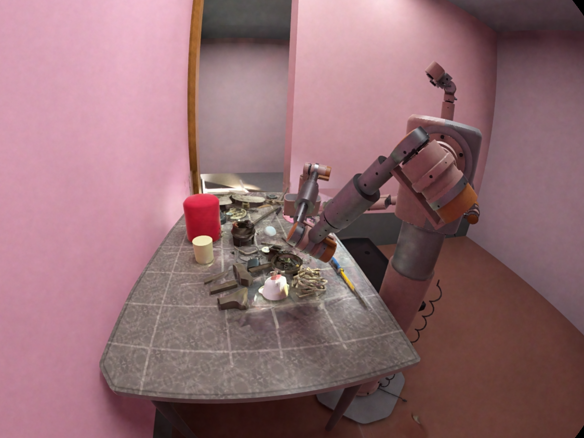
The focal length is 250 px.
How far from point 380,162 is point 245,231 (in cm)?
70.3

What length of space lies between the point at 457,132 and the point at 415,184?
9.79 inches

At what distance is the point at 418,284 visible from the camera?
2.407 feet

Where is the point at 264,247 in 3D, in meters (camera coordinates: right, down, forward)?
(-0.109, 0.116, 0.995)

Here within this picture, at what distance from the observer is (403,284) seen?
75.7 cm

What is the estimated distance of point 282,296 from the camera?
74.5 centimetres

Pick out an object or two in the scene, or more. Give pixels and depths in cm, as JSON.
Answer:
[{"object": "brown curved block", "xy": [242, 276], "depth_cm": 79.2}, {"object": "pale yellow cylinder", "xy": [203, 245], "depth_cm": 85.5}, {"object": "curved brown-grey block", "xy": [240, 296], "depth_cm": 69.7}, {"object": "dark brown motor", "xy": [244, 234], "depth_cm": 99.9}, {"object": "red appliance housing", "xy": [195, 208], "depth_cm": 93.7}, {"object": "dark brown round housing", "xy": [276, 266], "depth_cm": 83.5}]

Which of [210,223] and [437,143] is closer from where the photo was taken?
[437,143]

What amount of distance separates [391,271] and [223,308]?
560mm

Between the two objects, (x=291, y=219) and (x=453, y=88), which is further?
(x=291, y=219)

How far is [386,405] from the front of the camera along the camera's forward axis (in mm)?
976

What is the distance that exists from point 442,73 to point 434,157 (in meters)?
0.409

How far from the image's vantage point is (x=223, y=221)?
1.201m

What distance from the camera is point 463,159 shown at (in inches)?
17.93

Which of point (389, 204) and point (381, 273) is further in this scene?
point (381, 273)

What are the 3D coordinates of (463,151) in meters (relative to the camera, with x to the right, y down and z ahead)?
(0.387, -0.152, 0.457)

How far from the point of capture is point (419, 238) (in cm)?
69.2

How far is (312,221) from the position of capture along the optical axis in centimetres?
124.9
